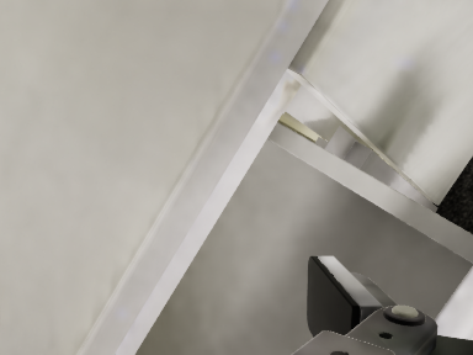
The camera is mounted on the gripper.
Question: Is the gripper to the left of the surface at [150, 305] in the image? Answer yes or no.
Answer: no

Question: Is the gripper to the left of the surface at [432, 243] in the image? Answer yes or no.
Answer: yes

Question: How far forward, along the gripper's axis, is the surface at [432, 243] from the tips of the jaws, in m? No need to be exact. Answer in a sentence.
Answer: Looking down the gripper's axis, the fingertips are behind the surface at [432, 243] by 0.22 m.

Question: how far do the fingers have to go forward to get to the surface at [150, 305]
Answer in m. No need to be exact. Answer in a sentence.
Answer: Along the tool axis, the surface at [150, 305] sits beyond the tool tip by 0.19 m.

